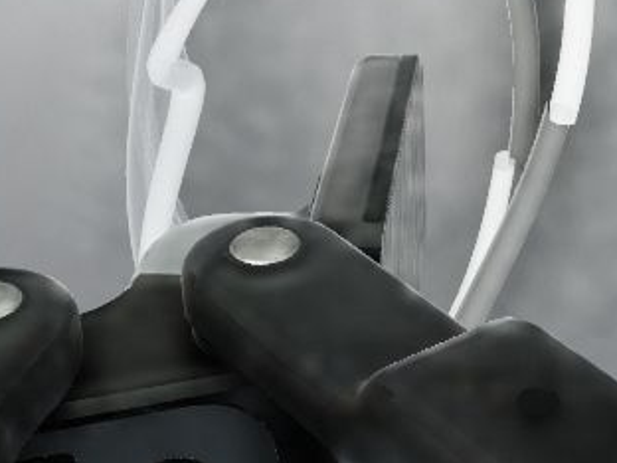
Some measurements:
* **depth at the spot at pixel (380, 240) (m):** 0.123
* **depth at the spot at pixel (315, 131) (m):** 0.281
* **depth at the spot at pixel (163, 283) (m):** 0.125
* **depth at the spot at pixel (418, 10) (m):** 0.267
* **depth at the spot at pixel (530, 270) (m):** 0.292
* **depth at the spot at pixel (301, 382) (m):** 0.104
